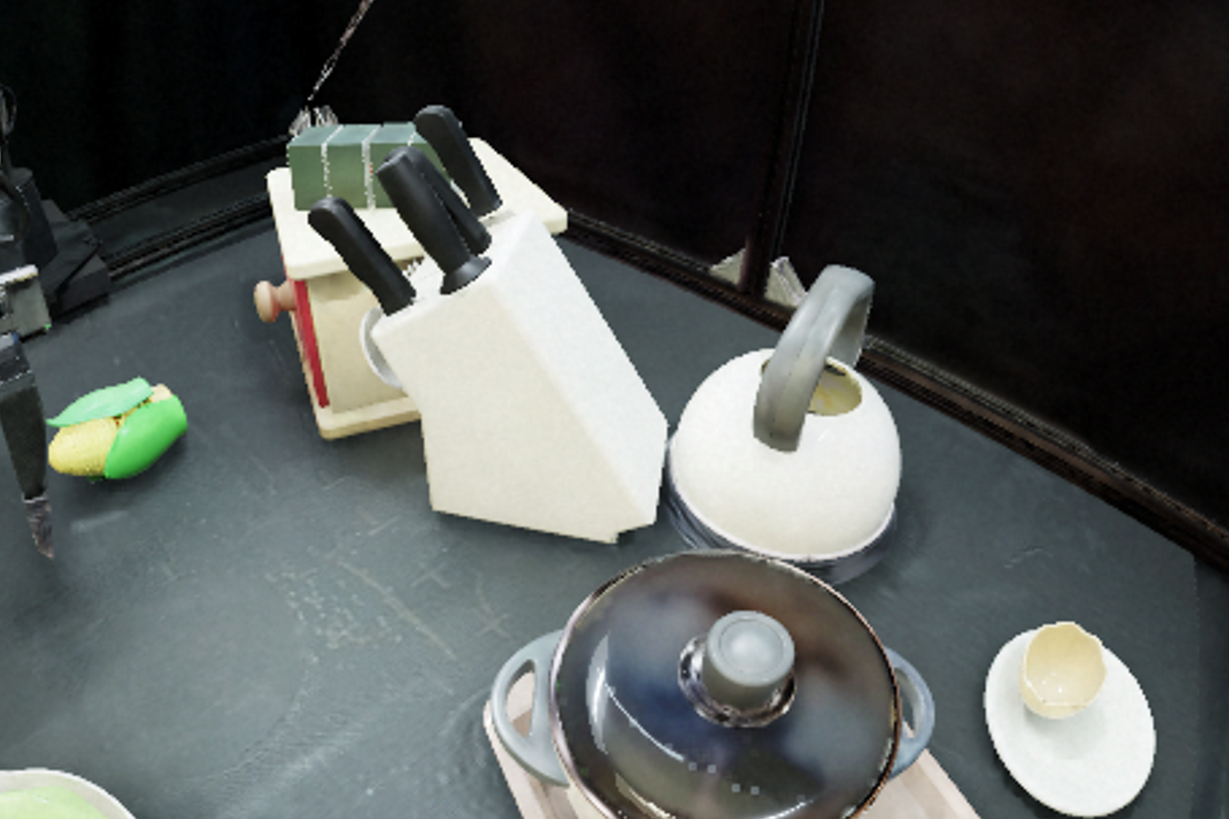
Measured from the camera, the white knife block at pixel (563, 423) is 29.3 cm away.
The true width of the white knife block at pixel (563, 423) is 10.6 cm.
